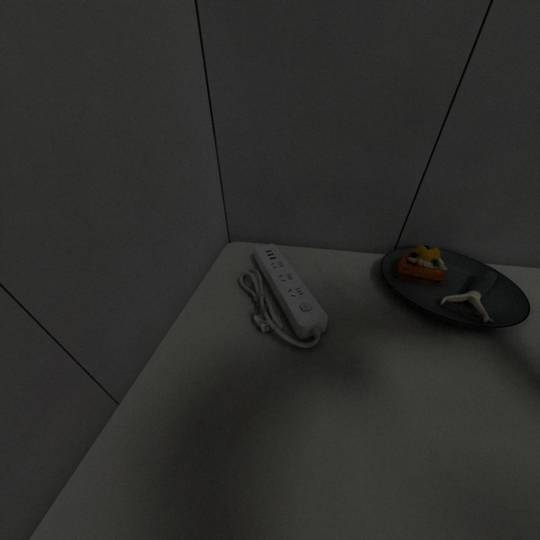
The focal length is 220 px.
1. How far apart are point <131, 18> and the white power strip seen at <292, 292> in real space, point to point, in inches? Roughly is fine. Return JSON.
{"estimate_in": 15}
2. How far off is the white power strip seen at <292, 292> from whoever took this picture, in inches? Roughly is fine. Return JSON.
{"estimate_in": 15}
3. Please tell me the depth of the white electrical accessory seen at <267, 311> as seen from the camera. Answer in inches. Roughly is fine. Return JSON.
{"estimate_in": 14}
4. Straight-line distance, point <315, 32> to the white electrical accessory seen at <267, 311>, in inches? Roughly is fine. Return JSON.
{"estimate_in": 17}
